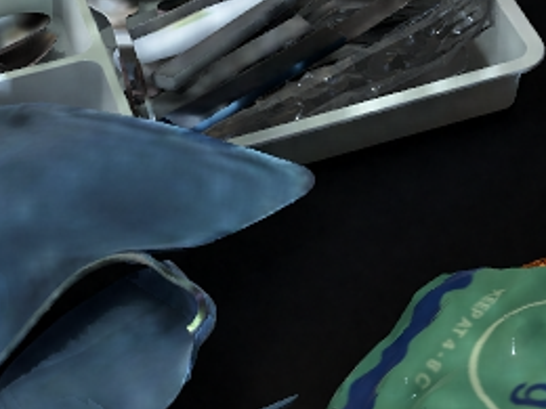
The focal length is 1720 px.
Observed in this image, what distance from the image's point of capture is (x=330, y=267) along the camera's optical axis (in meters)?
0.870

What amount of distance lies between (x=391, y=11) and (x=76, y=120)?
19.5 centimetres

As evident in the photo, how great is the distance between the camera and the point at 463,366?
2.446ft

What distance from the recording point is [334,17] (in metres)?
0.976

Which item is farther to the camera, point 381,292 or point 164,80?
point 164,80

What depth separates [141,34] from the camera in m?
0.973

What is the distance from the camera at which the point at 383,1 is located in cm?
96.4

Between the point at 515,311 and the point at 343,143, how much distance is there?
7.32 inches

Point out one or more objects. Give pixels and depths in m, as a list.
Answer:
- spoon (11,26): 0.993 m
- wrapped fork (393,51): 0.922 m
- blue towel (80,208): 0.815 m

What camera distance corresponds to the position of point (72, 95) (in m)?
0.935

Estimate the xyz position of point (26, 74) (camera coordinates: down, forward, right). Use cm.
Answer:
(-6.9, 91.9, -13.1)

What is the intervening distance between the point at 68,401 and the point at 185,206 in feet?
0.407

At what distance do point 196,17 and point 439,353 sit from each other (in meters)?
0.300

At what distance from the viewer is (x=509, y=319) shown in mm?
750

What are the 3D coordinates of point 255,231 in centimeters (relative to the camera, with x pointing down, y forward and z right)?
(1.4, 89.0, -0.9)

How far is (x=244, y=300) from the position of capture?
2.813 feet
